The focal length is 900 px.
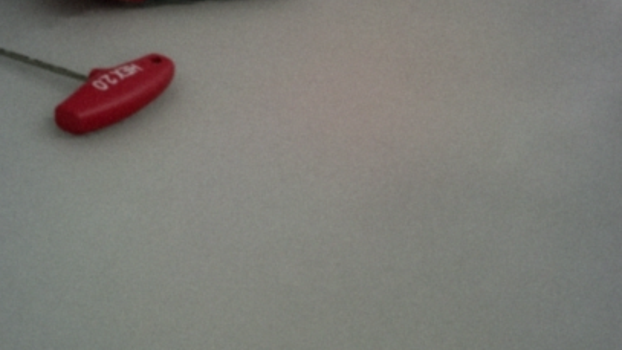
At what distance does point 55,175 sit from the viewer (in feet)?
1.172

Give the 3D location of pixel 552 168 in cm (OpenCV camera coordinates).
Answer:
(11.9, -0.3, 44.7)

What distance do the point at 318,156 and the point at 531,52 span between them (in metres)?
0.231

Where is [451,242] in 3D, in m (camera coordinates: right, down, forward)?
(0.058, 0.028, 0.372)

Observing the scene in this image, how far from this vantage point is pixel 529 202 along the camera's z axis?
41.3cm

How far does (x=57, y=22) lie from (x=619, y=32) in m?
0.398

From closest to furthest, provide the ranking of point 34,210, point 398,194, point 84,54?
point 34,210, point 398,194, point 84,54

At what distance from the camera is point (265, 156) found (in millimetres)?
402

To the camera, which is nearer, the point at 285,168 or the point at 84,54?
the point at 285,168

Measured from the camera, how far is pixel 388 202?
389 millimetres

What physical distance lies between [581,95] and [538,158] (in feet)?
0.336

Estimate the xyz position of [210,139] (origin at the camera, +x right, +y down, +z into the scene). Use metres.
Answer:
(-0.045, -0.016, 0.406)

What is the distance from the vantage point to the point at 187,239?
0.338 meters

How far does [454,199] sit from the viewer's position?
0.403 m

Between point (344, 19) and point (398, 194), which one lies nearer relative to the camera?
point (398, 194)

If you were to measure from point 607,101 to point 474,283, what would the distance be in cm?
23.4

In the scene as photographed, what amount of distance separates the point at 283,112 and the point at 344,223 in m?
0.095

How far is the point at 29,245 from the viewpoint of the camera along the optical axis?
31.6 cm

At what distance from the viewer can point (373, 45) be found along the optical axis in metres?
0.542

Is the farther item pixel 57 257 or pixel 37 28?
pixel 37 28

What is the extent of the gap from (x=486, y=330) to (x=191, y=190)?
0.129 metres

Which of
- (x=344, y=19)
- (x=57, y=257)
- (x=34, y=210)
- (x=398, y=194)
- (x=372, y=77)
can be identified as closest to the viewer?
(x=57, y=257)

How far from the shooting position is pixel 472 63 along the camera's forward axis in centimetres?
54.8
